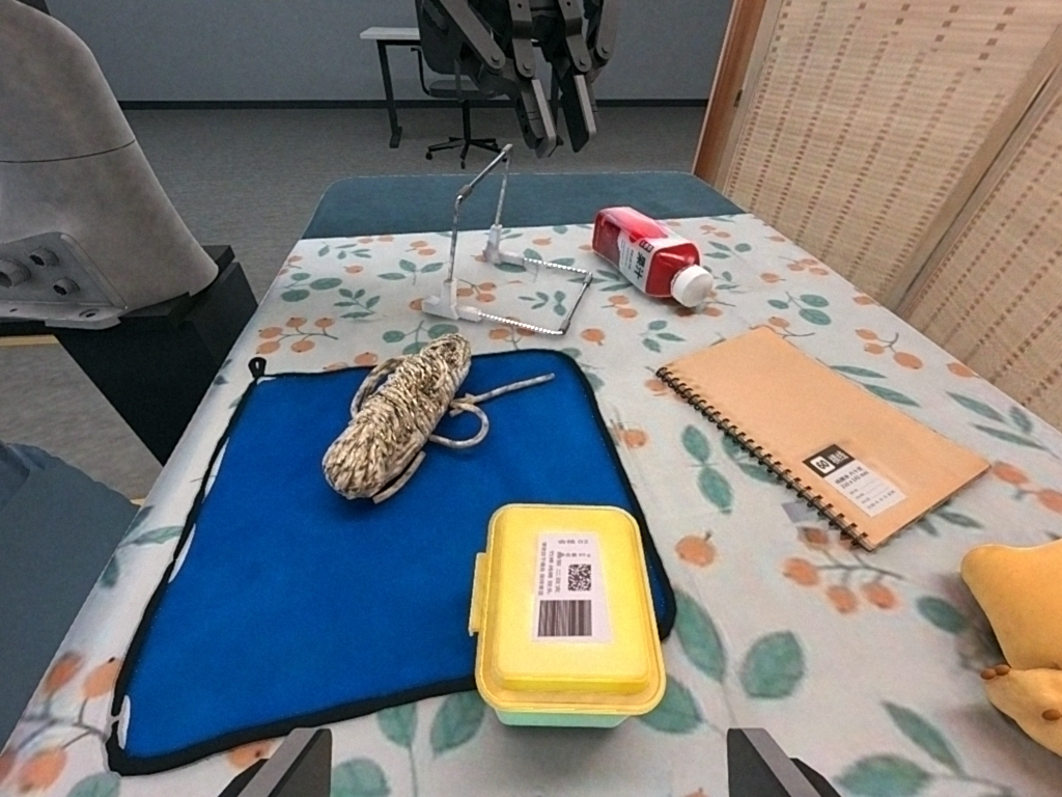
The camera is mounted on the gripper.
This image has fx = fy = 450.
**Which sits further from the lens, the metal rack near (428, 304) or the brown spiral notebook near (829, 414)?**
My answer is the metal rack.

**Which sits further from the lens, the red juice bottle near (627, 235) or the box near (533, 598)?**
My answer is the red juice bottle.

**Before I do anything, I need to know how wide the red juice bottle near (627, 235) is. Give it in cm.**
It measures about 7.2 cm.

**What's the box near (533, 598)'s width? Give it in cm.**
Best guess: 7.9 cm.

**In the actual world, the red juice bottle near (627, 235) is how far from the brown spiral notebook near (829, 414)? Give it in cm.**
About 29.0 cm.

